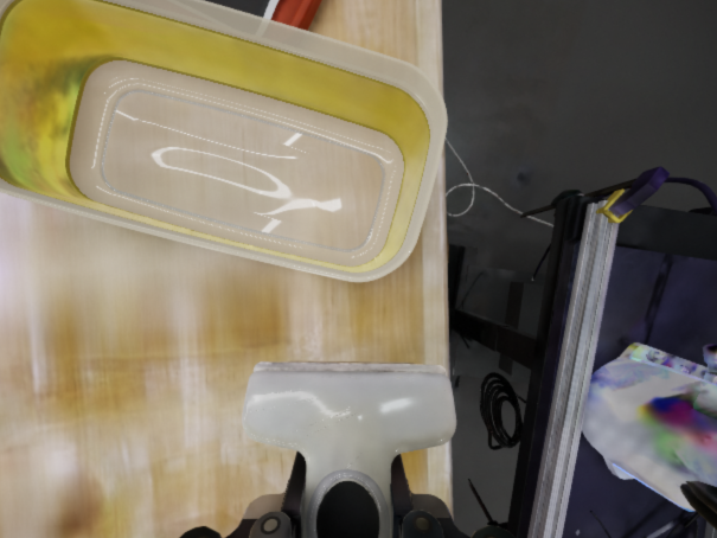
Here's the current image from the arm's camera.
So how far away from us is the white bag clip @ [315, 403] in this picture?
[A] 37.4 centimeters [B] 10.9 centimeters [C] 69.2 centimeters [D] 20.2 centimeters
[B]
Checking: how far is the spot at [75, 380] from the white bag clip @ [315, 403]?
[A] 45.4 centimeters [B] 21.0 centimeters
[B]
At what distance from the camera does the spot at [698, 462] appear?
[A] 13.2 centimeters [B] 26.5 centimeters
[B]
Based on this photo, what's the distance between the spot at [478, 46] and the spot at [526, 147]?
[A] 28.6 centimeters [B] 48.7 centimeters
[B]
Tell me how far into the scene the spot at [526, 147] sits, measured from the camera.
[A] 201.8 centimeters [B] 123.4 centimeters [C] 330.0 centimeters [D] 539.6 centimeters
[B]
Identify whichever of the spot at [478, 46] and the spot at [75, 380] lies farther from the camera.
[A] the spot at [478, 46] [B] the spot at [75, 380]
[A]
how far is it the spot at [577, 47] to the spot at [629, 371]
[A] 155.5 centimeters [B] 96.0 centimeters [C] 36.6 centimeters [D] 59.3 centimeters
[A]
